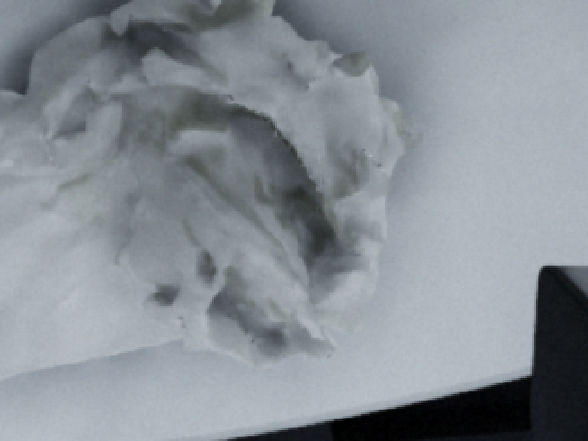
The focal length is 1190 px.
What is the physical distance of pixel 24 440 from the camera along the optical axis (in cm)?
20.1

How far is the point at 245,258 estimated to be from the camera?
0.147 m

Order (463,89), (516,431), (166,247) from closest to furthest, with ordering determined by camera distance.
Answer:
(166,247)
(463,89)
(516,431)

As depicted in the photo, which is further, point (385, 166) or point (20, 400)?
point (20, 400)

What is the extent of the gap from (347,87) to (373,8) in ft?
0.077

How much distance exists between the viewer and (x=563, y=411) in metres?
0.129

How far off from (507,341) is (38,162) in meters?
0.083

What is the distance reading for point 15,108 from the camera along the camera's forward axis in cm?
17.0

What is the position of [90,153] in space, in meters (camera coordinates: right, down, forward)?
(-0.028, -0.009, 0.164)

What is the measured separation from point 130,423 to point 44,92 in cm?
6.2

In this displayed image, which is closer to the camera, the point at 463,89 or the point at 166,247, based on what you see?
the point at 166,247

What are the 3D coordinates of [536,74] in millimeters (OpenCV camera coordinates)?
(38, -23, 189)

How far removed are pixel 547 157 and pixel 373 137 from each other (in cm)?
4.0

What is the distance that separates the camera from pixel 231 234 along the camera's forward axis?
14.6 cm

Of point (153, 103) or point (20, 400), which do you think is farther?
point (20, 400)

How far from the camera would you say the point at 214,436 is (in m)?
0.202

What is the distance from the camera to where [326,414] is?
0.202 metres

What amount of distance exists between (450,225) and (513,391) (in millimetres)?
708

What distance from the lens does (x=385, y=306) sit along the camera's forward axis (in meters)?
0.197

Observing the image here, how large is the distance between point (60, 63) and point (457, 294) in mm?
75

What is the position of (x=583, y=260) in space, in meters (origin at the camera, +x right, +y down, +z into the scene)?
(0.047, 0.006, 0.197)

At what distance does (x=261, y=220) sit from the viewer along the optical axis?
15.9cm

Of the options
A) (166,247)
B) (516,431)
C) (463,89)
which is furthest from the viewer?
(516,431)
